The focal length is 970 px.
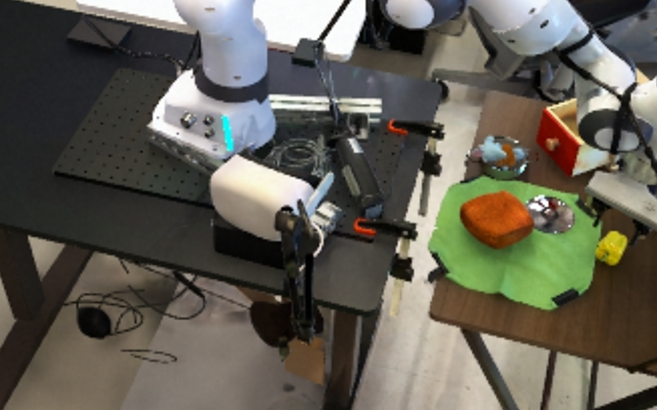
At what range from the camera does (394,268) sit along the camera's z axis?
171.9 centimetres

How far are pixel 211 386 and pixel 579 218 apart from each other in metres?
1.01

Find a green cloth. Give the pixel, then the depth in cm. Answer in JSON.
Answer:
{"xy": [535, 284], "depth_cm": 172.4}

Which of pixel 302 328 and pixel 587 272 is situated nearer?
pixel 302 328

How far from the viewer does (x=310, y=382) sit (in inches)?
93.94

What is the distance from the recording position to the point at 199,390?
7.738ft

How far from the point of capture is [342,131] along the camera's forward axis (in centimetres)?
177.7

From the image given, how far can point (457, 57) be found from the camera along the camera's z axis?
10.726ft

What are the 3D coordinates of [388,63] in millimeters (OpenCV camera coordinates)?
(201, -473, 3232)

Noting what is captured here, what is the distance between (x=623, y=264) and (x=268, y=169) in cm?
68.8

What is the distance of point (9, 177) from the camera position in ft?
5.77

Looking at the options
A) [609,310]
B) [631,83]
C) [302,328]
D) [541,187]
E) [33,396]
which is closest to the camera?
[302,328]

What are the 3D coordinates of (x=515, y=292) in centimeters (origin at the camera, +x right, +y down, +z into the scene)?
(32.8, 15.3, 170.9)

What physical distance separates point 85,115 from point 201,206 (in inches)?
13.34

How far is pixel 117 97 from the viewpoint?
6.227 ft

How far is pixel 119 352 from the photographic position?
2.42 meters

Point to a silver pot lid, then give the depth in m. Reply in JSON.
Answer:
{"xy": [555, 212], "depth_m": 1.838}

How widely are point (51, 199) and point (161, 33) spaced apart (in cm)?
50.8

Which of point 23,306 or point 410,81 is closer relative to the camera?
point 410,81
